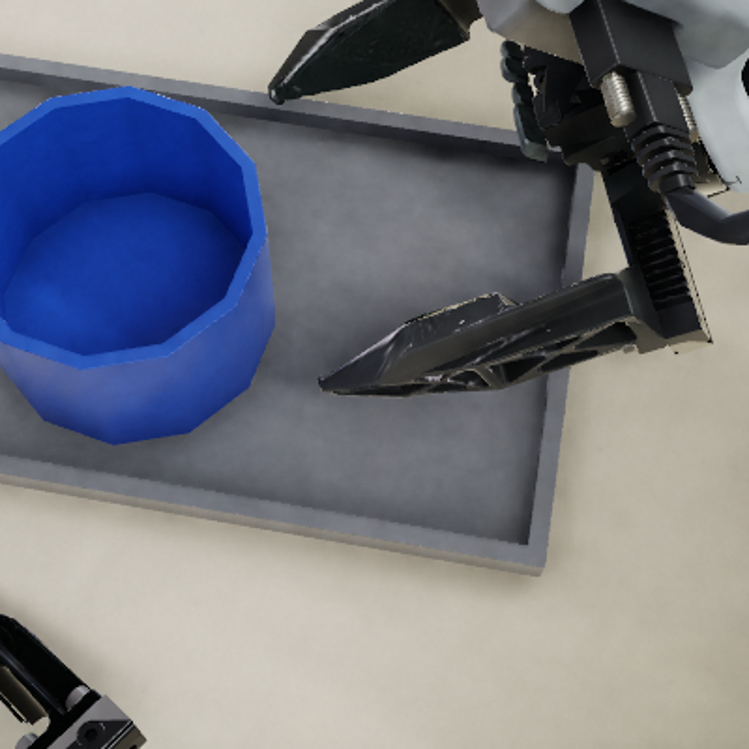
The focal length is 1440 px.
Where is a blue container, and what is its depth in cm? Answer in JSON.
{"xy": [132, 319], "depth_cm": 39.4}
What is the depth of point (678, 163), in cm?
25.4
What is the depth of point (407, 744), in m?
0.357
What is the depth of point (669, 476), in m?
0.383
